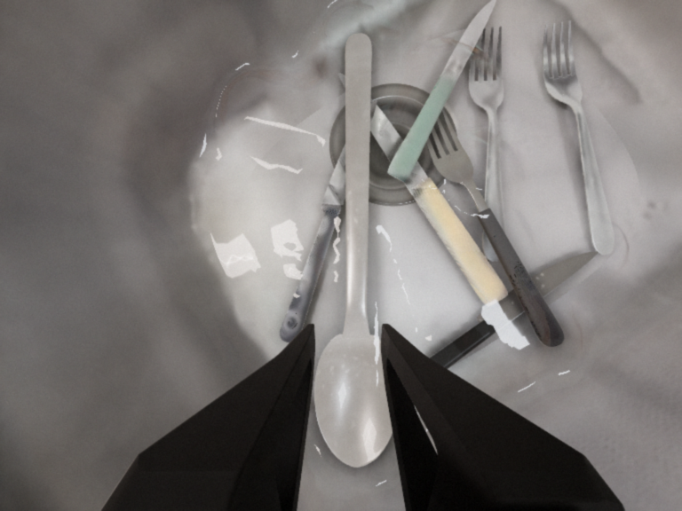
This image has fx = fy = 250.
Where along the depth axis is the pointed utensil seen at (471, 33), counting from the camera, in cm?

That's 18.0 centimeters.

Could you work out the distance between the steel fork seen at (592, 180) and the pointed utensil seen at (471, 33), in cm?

~13.5 centimeters

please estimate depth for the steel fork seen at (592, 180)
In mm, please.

That's 175 millimeters.

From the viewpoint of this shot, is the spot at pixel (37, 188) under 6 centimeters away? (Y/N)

N.

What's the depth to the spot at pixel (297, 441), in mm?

About 84 millimeters.

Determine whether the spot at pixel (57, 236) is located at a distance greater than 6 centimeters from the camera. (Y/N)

Y.

